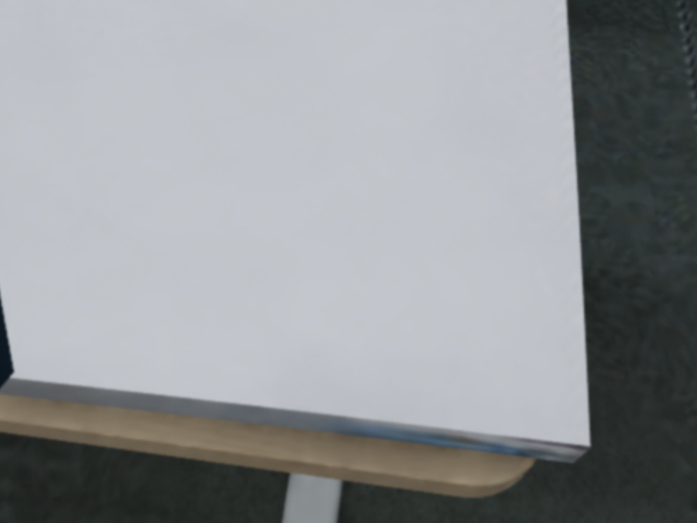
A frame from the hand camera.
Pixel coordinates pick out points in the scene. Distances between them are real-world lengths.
Distance of pixel (73, 363) relative to pixel (365, 155)?
Answer:
about 11.9 centimetres
Could you work out the distance between pixel (169, 272) and pixel (13, 117)?
Answer:
about 9.5 centimetres
How far is pixel (169, 272) from me, looking through this camera?
Answer:
about 23.0 centimetres
